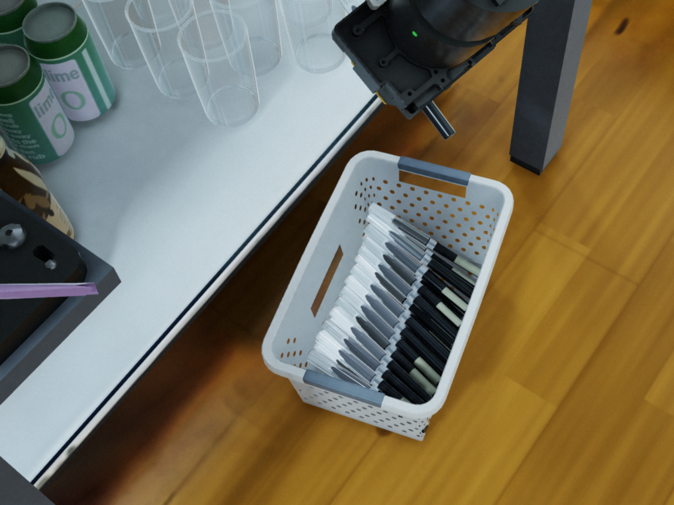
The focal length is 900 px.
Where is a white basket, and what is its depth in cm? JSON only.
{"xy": [316, 259], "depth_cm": 83.9}
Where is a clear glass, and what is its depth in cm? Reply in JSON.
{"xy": [216, 80], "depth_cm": 81.5}
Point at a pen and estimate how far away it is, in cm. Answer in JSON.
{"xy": [364, 367], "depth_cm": 84.7}
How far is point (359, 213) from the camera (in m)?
0.916
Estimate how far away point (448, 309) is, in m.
0.882
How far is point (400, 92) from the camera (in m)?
0.502
